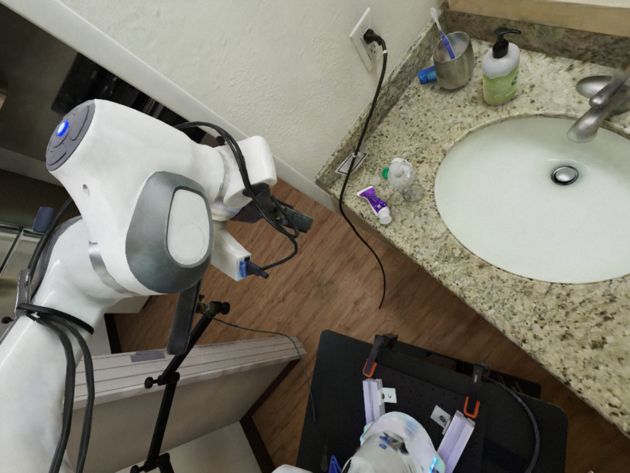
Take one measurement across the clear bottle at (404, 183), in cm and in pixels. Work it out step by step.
True size ~ 5.7 cm
Endpoints: (396, 190), (417, 175)
Apparent size = sqrt((417 - 396)**2 + (190 - 175)**2) = 26 px
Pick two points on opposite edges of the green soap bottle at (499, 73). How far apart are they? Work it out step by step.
True size ~ 7.7 cm
Endpoints: (482, 72), (518, 75)
Apparent size = sqrt((518 - 482)**2 + (75 - 72)**2) = 36 px
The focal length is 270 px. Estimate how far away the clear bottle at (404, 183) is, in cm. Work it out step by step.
Distance = focal length * true size / apparent size = 270 * 5.7 / 26 = 59.2 cm
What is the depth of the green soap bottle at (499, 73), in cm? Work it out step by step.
Distance = focal length * true size / apparent size = 270 * 7.7 / 36 = 57.8 cm
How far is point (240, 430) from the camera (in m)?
1.709
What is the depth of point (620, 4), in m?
0.454
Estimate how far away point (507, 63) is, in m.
0.546
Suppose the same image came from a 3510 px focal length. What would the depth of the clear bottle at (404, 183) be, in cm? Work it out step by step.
Distance = focal length * true size / apparent size = 3510 * 5.7 / 26 = 769.5 cm
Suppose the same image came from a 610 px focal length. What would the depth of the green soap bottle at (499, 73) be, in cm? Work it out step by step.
Distance = focal length * true size / apparent size = 610 * 7.7 / 36 = 130.5 cm
